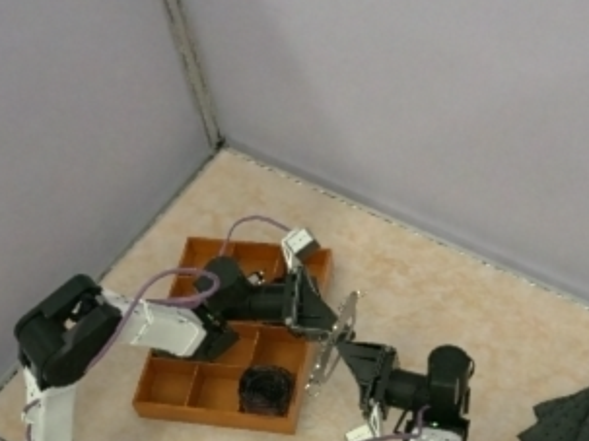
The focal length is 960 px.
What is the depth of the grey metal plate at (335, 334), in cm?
137.4
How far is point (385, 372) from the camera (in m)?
1.336
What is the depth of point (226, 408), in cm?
158.4
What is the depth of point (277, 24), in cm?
159.7
